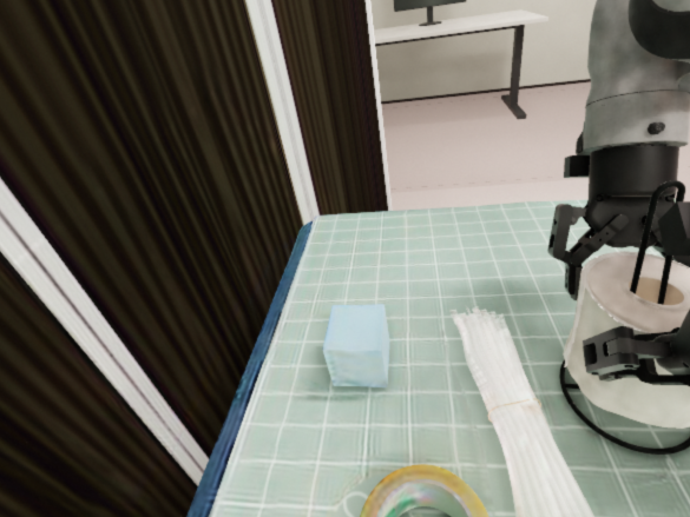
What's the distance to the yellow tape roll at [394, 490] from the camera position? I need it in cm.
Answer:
32.6 cm
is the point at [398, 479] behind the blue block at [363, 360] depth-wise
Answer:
No
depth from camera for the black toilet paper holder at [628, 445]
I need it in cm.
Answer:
35.3 cm
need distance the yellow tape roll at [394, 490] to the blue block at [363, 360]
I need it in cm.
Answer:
13.1 cm
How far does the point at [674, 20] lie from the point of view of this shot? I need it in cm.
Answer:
22.3 cm
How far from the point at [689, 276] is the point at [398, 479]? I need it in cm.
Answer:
32.7 cm
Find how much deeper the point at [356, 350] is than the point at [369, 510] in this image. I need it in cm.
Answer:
10.1 cm
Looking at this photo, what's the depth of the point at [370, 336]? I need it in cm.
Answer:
43.0 cm
